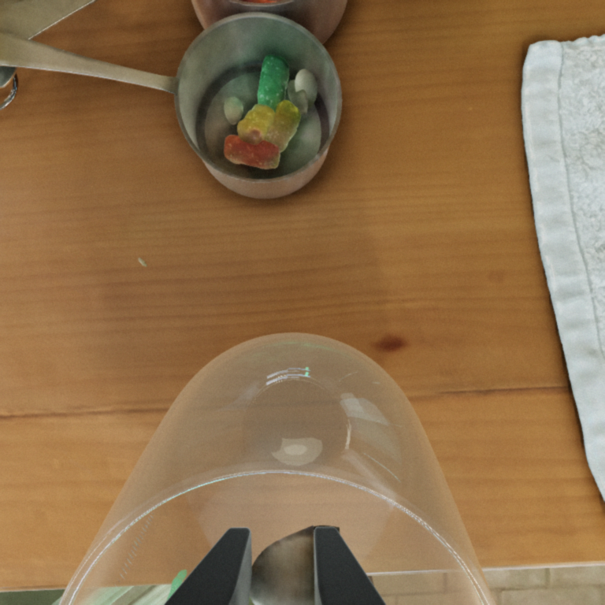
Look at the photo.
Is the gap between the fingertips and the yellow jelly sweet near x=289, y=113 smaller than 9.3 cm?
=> no
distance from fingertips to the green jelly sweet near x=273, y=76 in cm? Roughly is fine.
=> 16
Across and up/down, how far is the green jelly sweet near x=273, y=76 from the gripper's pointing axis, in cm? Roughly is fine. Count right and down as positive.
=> [-1, -13]
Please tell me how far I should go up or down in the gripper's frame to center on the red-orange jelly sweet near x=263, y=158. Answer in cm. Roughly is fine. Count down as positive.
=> -10
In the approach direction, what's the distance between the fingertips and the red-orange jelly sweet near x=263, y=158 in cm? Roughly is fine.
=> 9
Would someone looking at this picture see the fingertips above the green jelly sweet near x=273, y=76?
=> no
